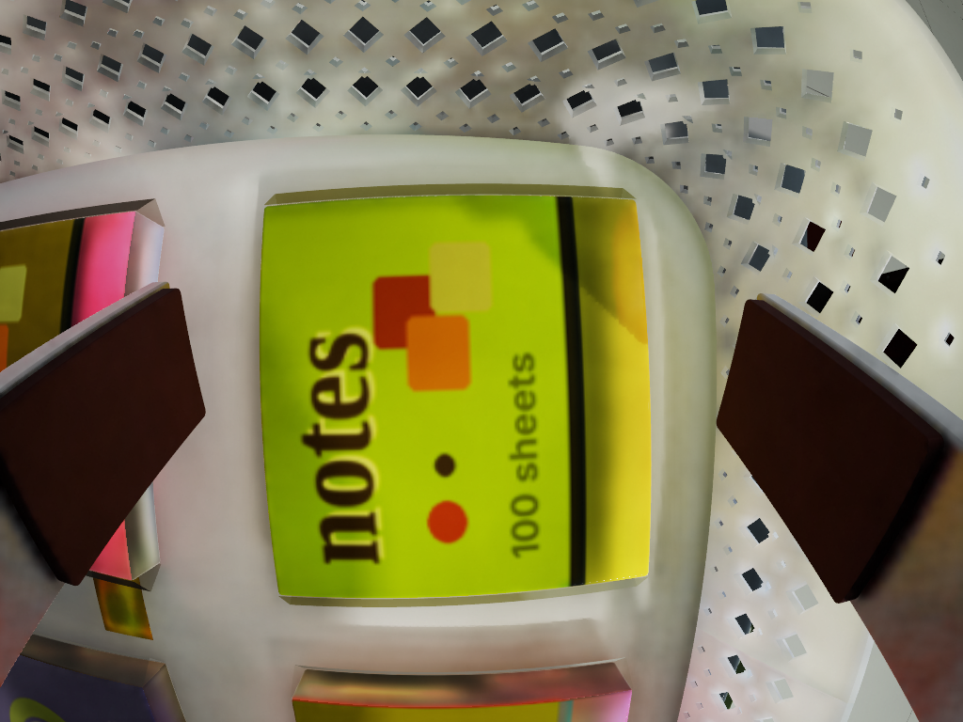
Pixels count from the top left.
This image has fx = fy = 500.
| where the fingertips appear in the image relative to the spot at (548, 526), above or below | Above. |
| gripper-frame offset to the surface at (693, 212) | Right 0.06 m; up 0.02 m; forward 0.05 m. |
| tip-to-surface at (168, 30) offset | Left 0.06 m; up 0.06 m; forward 0.02 m. |
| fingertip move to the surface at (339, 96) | Left 0.03 m; up 0.04 m; forward 0.04 m. |
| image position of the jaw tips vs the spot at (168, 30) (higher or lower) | Lower. |
